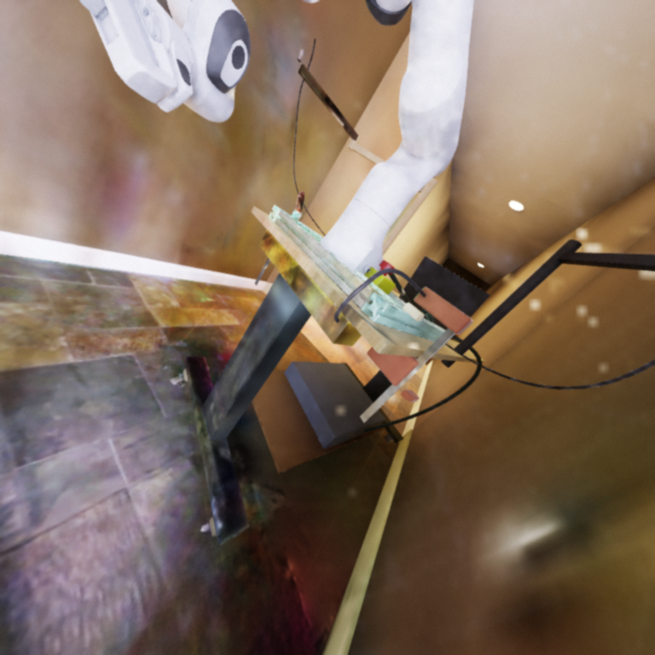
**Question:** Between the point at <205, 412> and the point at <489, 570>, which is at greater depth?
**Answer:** the point at <205, 412>

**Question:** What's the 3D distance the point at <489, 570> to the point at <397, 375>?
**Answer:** 15.4 inches

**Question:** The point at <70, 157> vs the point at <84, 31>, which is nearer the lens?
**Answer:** the point at <84, 31>

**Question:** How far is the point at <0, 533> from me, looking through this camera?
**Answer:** 17.2 inches

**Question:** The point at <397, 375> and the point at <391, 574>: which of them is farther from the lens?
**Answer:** the point at <391, 574>

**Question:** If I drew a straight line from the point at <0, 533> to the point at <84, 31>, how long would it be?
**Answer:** 53.8 inches

